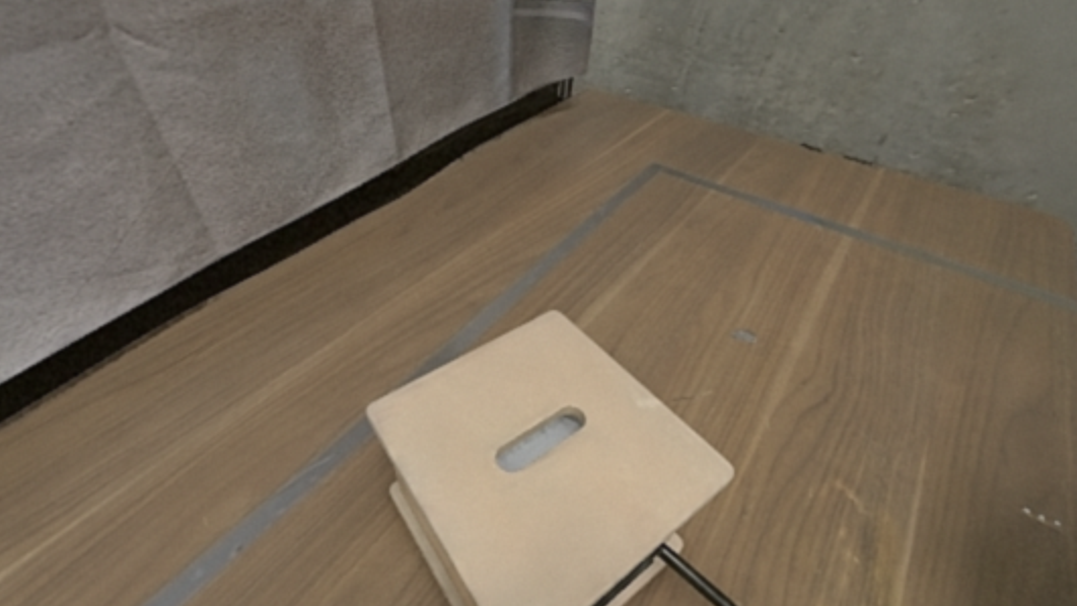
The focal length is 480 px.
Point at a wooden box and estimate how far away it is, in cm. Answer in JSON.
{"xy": [495, 560], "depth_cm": 22.3}
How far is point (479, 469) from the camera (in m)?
0.256
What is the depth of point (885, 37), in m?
0.669
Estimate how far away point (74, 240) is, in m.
0.365
